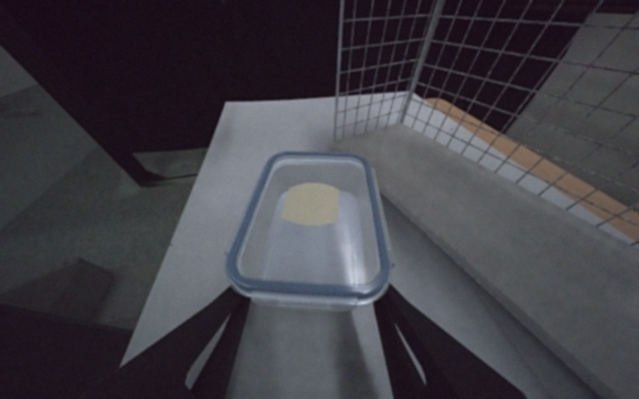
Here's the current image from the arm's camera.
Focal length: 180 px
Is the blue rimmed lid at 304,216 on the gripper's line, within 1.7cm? no
